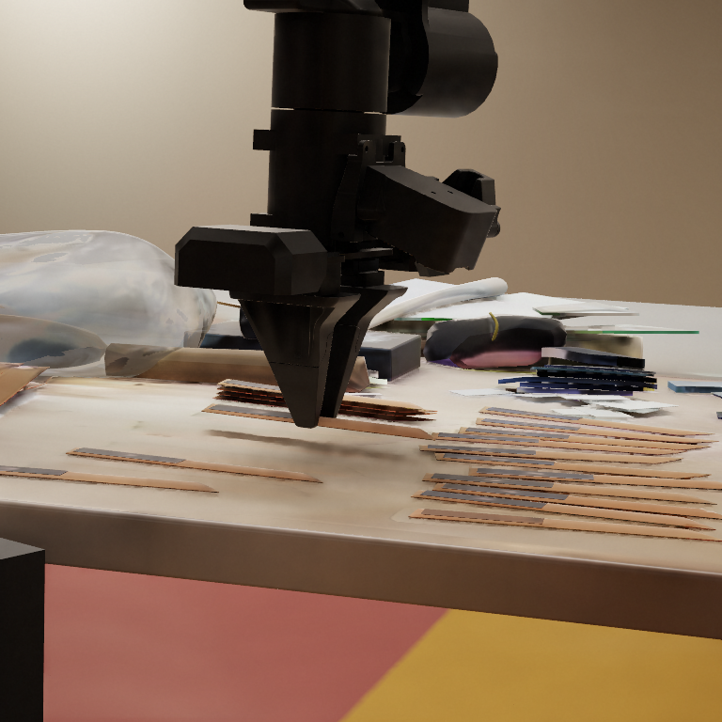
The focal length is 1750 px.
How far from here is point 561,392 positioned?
3.465 feet

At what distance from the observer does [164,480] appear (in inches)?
30.37

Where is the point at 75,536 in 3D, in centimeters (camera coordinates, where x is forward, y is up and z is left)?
(72.1, -7.2, 11.8)

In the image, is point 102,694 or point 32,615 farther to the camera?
point 102,694

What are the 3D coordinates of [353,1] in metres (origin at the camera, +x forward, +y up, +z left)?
(0.828, 0.170, 0.003)

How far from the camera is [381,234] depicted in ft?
2.711

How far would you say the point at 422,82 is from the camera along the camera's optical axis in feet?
2.866

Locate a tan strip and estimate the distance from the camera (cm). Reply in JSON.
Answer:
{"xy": [331, 421], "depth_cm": 87.4}

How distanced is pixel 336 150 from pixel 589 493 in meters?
0.203

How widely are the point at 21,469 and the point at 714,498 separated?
12.24 inches

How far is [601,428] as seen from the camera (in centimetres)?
95.7

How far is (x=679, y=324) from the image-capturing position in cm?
151.6

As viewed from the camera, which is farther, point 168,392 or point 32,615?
point 168,392

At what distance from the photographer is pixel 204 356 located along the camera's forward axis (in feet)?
3.478

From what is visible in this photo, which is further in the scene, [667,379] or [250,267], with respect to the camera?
[667,379]

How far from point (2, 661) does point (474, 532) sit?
0.628 ft

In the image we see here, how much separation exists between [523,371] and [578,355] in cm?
5.6

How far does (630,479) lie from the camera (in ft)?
2.660
